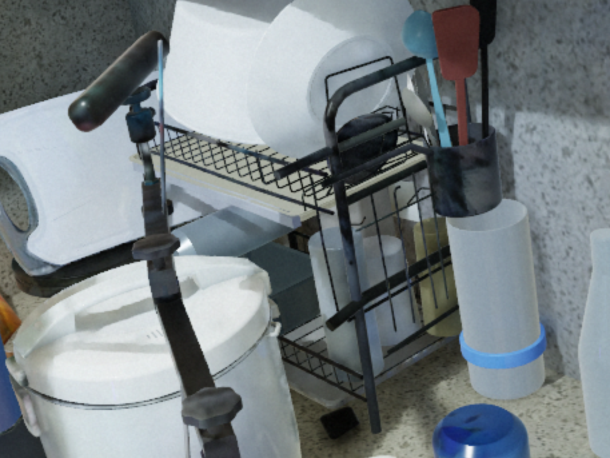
Distance from camera: which is greater, the spot at pixel (530,47) or the spot at pixel (27,289)? Answer: spot at pixel (27,289)
distance the tall container located at (503,289) and the black dish rack located at (307,366)
Report lengths in feet. Answer: 1.0
What's the distance between the spot at pixel (577,241) and the spot at pixel (530,47) (feet)? Answer: 0.7
how much farther is the black dish rack located at (307,366) compared to the spot at pixel (138,76)
Report lengths in feet. Answer: 1.4
Please estimate how far the spot at pixel (239,48) lies from the spot at pixel (27,289). Report lengths in feet. Answer: 1.5
Depth reading at the tall container located at (503,289) (feet)? Answer: 4.2
dist the spot at pixel (517,104) to the spot at pixel (138,76) (feet)? Answer: 1.5
